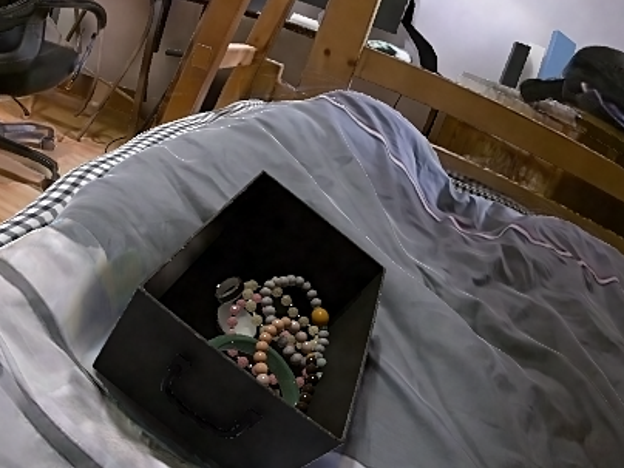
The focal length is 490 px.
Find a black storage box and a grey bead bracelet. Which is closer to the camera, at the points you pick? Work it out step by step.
Black storage box: pixel (187, 393), depth: about 23.4 cm
Grey bead bracelet: pixel (275, 283), depth: about 35.5 cm
Comparison: 23.4 < 35.5
Closer to the camera: black storage box
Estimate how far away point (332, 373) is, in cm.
29.6
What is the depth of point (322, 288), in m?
0.39
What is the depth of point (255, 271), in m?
0.40
